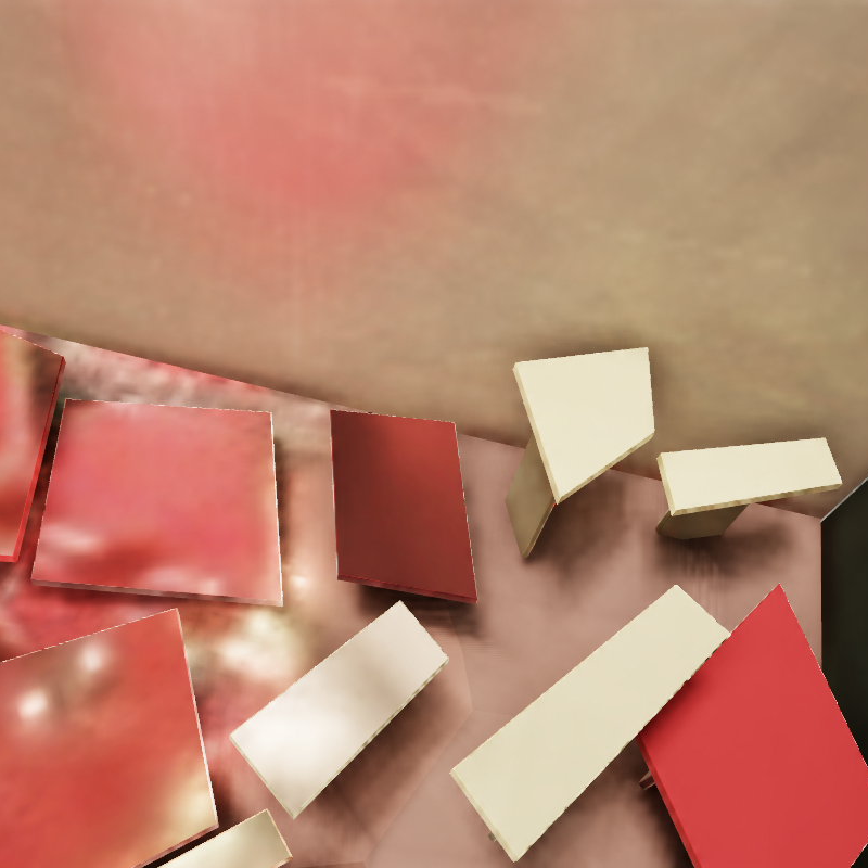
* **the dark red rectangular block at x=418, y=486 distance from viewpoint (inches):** 6
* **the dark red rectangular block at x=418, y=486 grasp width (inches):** 1
